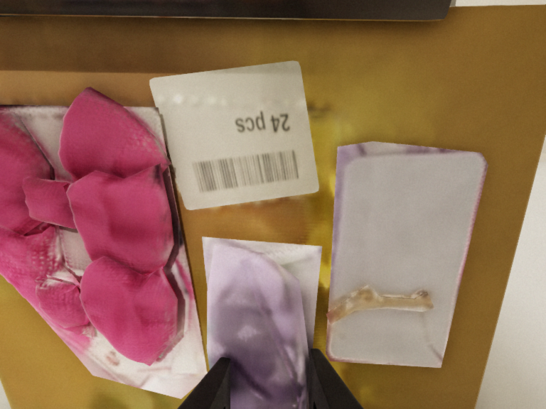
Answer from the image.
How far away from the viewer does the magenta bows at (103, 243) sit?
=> ~4.1 inches.
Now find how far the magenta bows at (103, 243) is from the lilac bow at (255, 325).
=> ~2.3 inches.
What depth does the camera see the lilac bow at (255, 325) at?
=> ~3.7 inches.
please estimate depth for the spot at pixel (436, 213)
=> ~4.5 inches.
